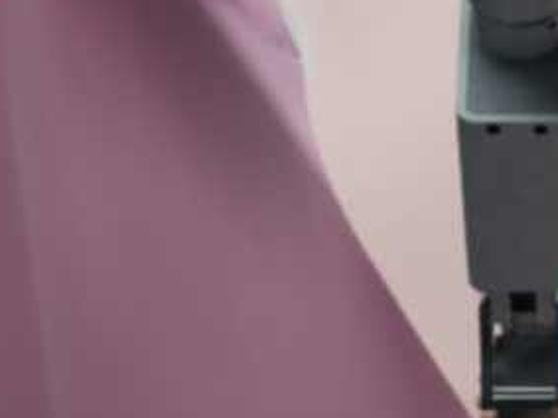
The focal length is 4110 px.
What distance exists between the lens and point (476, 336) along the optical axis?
167.9 centimetres

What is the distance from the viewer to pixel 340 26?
1.809m

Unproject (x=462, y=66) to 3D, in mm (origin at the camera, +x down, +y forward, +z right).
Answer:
(-51, 1478, 66)

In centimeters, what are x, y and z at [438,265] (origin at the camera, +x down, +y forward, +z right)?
(2.3, 170.7, 6.6)

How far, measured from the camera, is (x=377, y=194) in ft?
5.701

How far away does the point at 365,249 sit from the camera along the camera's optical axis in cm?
171.8

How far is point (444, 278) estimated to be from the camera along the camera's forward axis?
1702 mm

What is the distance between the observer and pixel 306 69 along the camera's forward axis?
5.883 ft

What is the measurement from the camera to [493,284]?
1.523 m

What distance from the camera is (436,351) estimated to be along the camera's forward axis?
1.676m

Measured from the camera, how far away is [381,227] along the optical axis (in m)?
1.724
